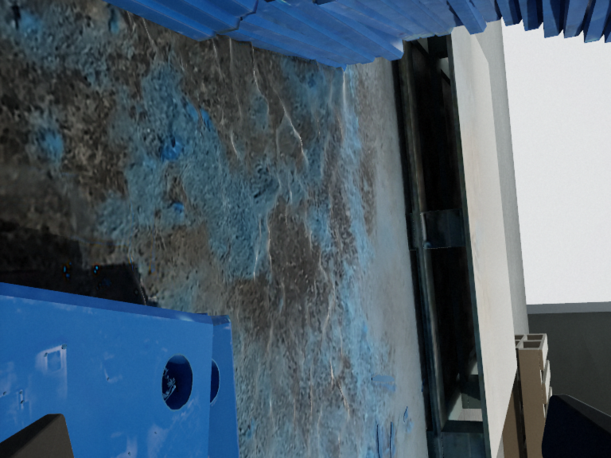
(1) How far away from the viewer does the pallet at (492, 315) sit (feet)? Tell me briefly.
Solution: I'd estimate 6.1ft.
(2) Which of pixel (36, 159) or pixel (423, 133) is the shorter distance from the camera? Tell me briefly.
Solution: Pixel (36, 159), it seems.
(3) Pixel (385, 75) is how far from the pallet at (492, 315) (feet)? Tell me briefly.
Solution: 2.7ft
(4) I'd like the distance from the camera to pixel (332, 398). In feet, please. Tell me briefly.
Solution: 3.4ft, roughly.
(5) How far off is pixel (138, 36) from whoever took this picture (feet)? Tell me briefly.
Solution: About 2.0ft from the camera.
(6) Please determine how far apart pixel (138, 36) and pixel (423, 133) are. In feet, please. Tell me briefly.
Solution: Somewhere around 4.9ft.
(7) In this picture, how far from the camera is pixel (385, 75) (feet)? Tell me briefly.
Solution: Somewhere near 5.2ft.
(8) How far does pixel (9, 345) lie from the point of view of this shot (feet)? Tell me briefly.
Solution: The camera is 1.0ft from pixel (9, 345).
